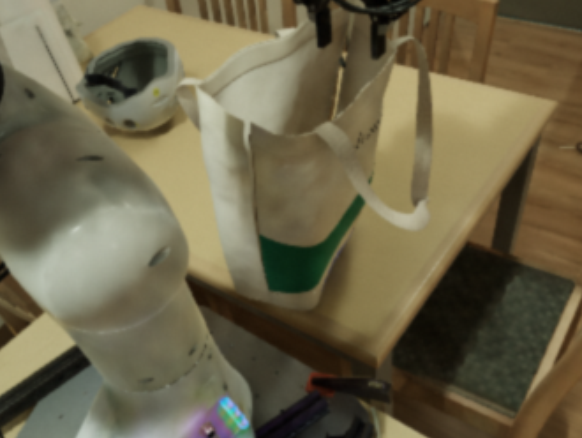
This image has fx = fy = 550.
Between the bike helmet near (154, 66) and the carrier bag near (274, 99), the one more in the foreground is the carrier bag.
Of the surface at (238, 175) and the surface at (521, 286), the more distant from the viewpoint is the surface at (521, 286).
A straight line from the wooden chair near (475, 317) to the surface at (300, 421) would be 704 mm long.
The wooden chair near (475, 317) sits 1185 mm from the camera.
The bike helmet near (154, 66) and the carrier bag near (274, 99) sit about 650 mm from each other.
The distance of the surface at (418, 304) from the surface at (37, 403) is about 561 mm.
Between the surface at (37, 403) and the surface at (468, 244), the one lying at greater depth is the surface at (468, 244).
